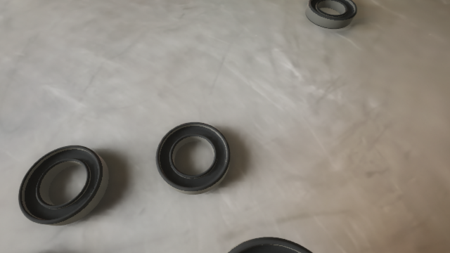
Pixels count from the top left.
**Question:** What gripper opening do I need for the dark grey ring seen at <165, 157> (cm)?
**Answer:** 7.2 centimetres.

